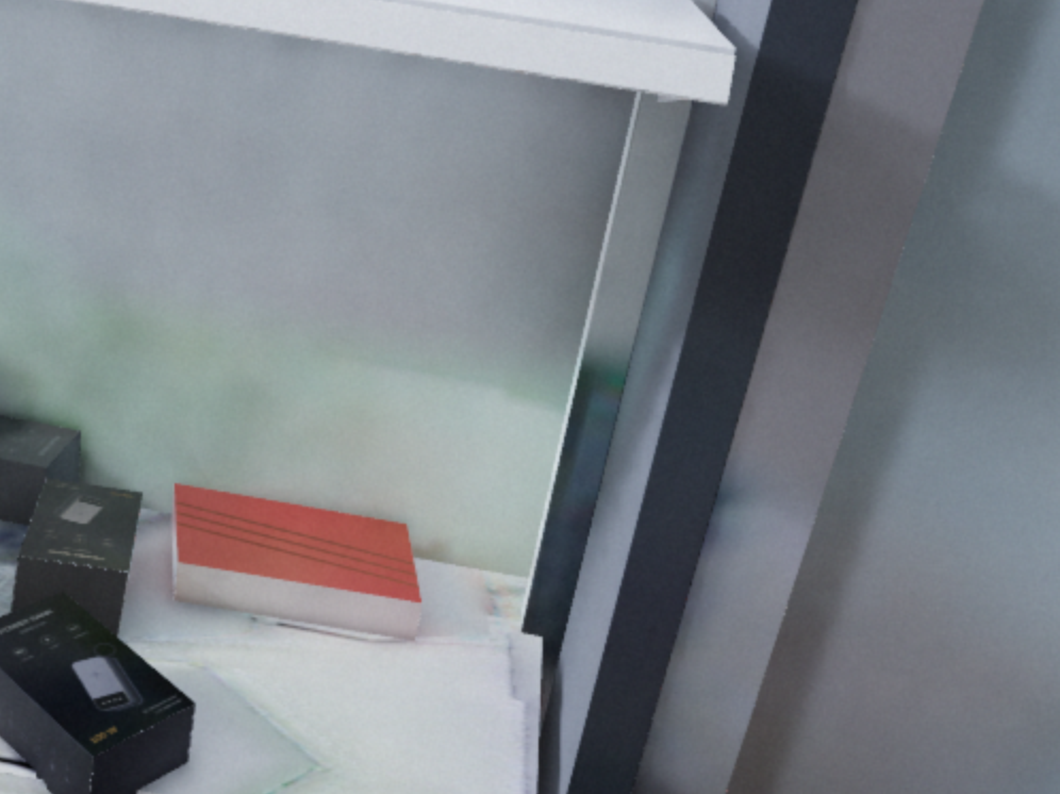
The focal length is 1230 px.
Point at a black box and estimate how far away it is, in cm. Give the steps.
Location: (116, 735)
Edge pixels: (19, 753), (127, 645)
Span in the image = sqrt((127 - 19)^2 + (753 - 645)^2) = 153 px
Physical span: about 11.9 cm
Distance from the camera = focal length * physical span / span in the image = 1230 * 11.9 / 153 = 95.7 cm
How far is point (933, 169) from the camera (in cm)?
77.4
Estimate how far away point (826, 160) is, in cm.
77.4
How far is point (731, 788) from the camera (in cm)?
97.7
